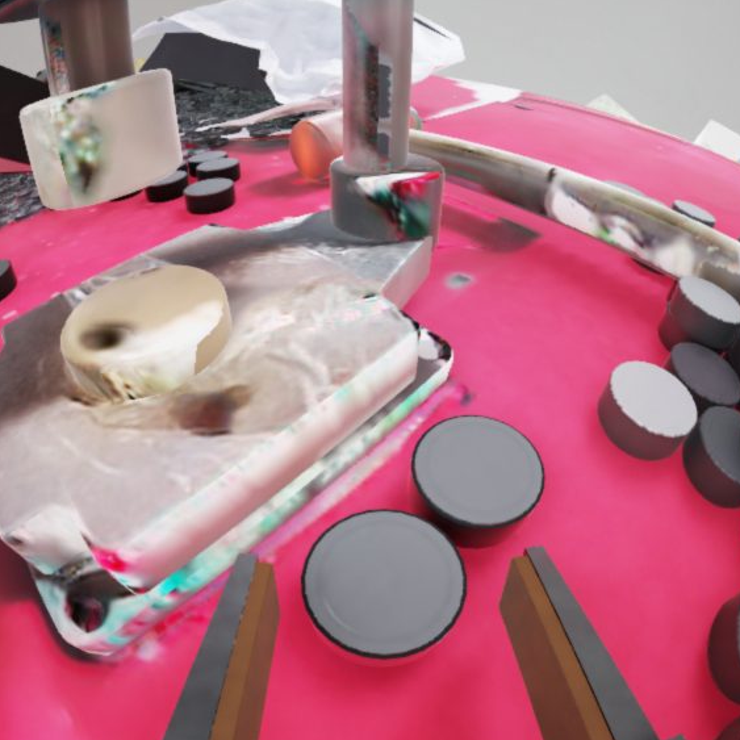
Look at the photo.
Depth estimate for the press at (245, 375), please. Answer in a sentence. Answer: The press at (245, 375) appears at a camera distance of 10.3 cm.
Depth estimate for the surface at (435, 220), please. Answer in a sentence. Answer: The surface at (435, 220) appears at a camera distance of 16.1 cm.
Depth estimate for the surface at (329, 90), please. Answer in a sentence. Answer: The surface at (329, 90) appears at a camera distance of 34.8 cm.
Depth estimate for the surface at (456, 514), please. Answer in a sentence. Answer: The surface at (456, 514) appears at a camera distance of 9.5 cm.
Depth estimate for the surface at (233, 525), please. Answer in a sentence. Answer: The surface at (233, 525) appears at a camera distance of 9.3 cm.
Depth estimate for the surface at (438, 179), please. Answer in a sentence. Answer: The surface at (438, 179) appears at a camera distance of 14.9 cm.
